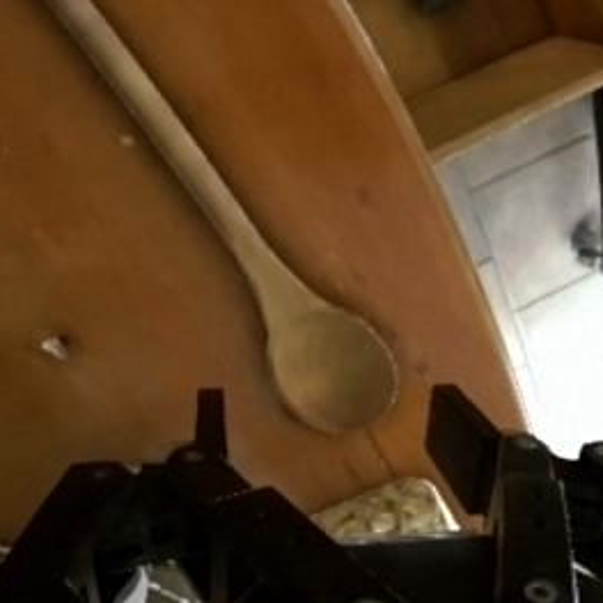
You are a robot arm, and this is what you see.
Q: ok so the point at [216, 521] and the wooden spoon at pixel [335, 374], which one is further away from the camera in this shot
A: the wooden spoon at pixel [335, 374]
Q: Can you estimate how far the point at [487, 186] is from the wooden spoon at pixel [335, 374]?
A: approx. 0.995 m
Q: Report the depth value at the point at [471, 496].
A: approx. 0.140 m
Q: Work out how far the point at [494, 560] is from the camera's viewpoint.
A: approx. 0.093 m
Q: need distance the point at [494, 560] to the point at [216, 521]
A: approx. 0.048 m
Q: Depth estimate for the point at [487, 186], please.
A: approx. 1.179 m
